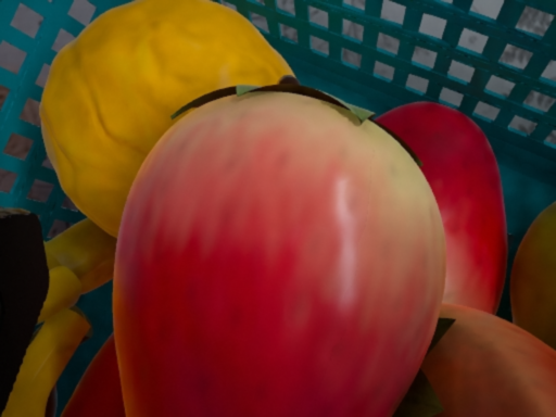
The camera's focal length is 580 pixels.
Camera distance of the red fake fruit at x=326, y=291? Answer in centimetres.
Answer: Around 7.7 cm
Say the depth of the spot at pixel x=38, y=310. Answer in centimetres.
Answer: Around 8.2 cm
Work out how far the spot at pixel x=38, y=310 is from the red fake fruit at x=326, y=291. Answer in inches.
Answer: Around 1.6 in
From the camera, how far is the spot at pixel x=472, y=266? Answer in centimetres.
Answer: Around 13.6 cm
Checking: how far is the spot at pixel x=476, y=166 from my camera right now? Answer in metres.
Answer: Around 0.148 m
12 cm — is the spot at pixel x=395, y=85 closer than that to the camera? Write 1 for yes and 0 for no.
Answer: 0
